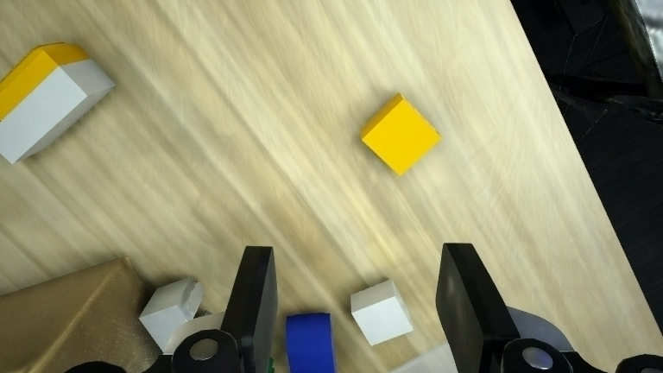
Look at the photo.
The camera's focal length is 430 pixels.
Question: How do I get my jaws over to the orange block at 396,121? Need all three directions.
Answer: Right: 2.9 centimetres, then up: 1.1 centimetres, then forward: 12.4 centimetres.

Question: To point the jaws dead-on at the white block at 380,315, how much should they move horizontally and vertically in the end effector's frame?
Answer: Right: 2.5 centimetres, then down: 12.3 centimetres.

Question: Check: the spot at 119,331 lies to the left of the end effector? (Y/N)
Answer: Y.

Question: Along the approach direction, how far is the white block at 380,315 past the fingertips?
Answer: 12.3 centimetres.

Question: Please estimate the fingertips' distance from the spot at 229,17.
Answer: 17.6 centimetres.

Question: Which way, and how far, should the hand shift sideways to be centered on the spot at 616,9?
Answer: Right: 19.6 centimetres.

Question: In the image, to point at the spot at 616,9, up or down for the end effector?
Answer: Up.

